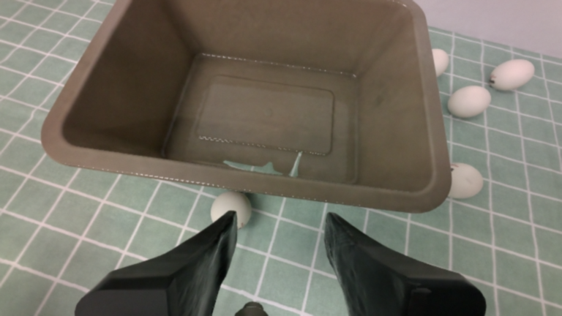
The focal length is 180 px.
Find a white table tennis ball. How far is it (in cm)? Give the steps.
Pixel: (470, 97)
Endpoints: (469, 86), (469, 116)
Size in pixels = 116 - 86 = 30 px
True size ≈ 3.8 cm
Depth = focal length · true size / size in pixels = 180 · 3.8 / 30 = 22.8 cm
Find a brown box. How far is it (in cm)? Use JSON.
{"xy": [359, 123], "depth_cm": 24.2}
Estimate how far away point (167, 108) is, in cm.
22.8
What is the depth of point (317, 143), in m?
0.235
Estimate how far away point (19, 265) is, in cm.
18.4
